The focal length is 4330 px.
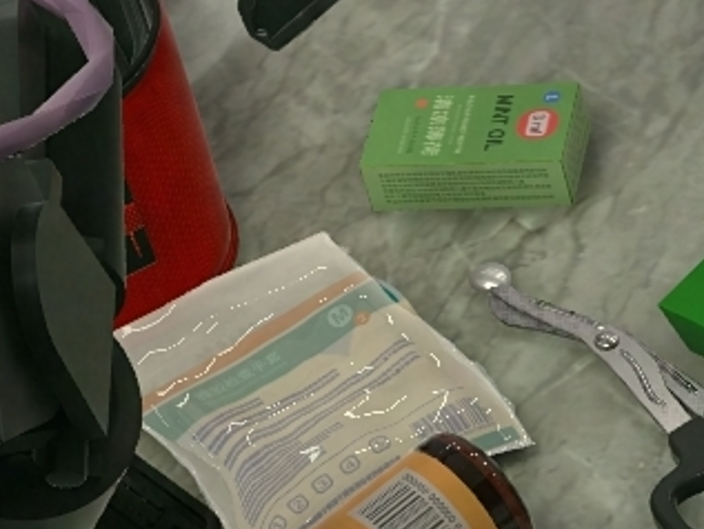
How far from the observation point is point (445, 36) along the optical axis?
1.374 m

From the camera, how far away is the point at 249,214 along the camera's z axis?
133.4 cm

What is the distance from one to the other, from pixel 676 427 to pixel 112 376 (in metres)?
0.300

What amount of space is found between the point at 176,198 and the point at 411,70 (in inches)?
4.60

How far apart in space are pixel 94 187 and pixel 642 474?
0.288m

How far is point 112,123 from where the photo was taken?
991 mm

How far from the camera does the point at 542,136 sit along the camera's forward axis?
1.299m

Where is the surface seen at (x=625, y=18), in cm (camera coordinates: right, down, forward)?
(8.6, -7.7, 136.1)

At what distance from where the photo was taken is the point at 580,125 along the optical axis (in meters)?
1.313

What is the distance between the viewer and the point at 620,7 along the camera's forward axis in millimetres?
1365

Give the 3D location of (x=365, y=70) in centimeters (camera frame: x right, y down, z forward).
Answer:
(0.4, -6.2, 137.1)

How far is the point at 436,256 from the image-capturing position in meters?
1.301

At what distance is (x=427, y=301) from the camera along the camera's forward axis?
1287mm
